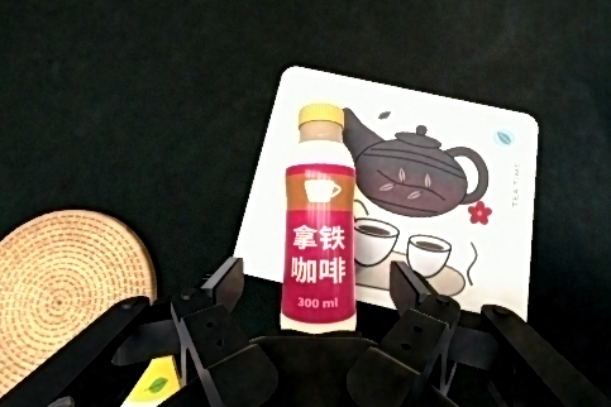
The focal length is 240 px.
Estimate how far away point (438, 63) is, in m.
0.26
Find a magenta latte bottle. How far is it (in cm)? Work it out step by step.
Pixel: (308, 210)
Edges: (286, 227), (354, 227)
Apparent span = 354 - 286 = 68 px
Actual span ~ 5.1 cm
Distance from the camera = focal length * actual span / apparent span = 240 * 5.1 / 68 = 18.0 cm
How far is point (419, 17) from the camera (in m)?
0.27
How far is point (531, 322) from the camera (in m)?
0.21
